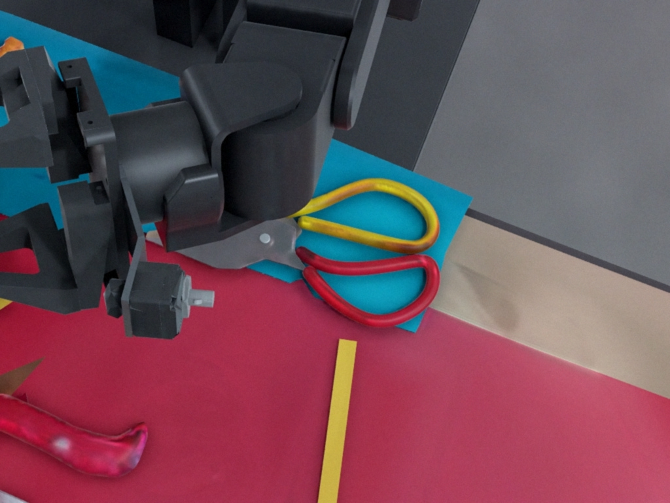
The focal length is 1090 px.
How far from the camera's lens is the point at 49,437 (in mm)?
721

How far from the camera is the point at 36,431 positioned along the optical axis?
72.2 centimetres

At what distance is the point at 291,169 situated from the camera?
547mm

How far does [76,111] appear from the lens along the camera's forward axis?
1.797 ft

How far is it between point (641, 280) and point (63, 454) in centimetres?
43.8

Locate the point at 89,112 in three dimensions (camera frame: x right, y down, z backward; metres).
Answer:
(-0.112, -0.063, -0.494)

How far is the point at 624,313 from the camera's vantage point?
0.799 metres

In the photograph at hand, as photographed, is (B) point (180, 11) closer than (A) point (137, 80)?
No

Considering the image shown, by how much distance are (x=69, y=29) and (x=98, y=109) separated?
0.968 metres

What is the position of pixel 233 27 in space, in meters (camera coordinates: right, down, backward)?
(-0.056, -0.124, -0.601)

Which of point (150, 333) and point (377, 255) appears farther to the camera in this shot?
point (377, 255)

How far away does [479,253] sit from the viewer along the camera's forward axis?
2.646ft

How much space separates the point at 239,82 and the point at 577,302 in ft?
1.195

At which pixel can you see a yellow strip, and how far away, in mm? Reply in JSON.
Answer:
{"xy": [339, 414], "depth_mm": 752}

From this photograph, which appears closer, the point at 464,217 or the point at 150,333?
the point at 150,333

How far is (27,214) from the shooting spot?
574 mm

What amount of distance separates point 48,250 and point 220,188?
10.0 centimetres

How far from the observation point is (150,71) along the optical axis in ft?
2.768
